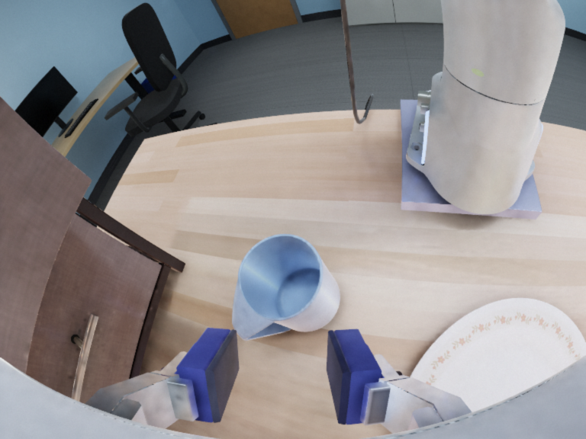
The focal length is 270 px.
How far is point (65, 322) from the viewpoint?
0.204 metres

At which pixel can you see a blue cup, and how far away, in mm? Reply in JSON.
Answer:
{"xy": [262, 302], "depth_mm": 269}

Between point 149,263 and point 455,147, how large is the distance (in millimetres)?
400

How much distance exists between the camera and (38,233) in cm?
9.0

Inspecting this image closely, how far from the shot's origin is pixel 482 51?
0.441 ft

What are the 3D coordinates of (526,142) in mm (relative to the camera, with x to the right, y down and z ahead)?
(226, -75, 182)

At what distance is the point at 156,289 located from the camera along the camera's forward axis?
1.117 ft

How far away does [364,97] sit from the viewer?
5.266 feet

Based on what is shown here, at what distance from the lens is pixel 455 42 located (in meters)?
0.154

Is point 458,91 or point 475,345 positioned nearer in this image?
point 458,91

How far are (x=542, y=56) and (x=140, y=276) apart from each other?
0.479 meters

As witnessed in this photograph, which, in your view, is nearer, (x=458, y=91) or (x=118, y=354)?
(x=458, y=91)

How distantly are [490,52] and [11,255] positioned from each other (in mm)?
314

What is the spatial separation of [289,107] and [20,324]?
1908mm

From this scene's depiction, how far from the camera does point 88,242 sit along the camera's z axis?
24.0 cm

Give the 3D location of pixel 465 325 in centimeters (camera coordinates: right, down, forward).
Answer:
(17.8, 11.0, 22.1)

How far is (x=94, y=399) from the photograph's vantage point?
0.040 m

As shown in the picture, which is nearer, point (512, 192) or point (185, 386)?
point (185, 386)
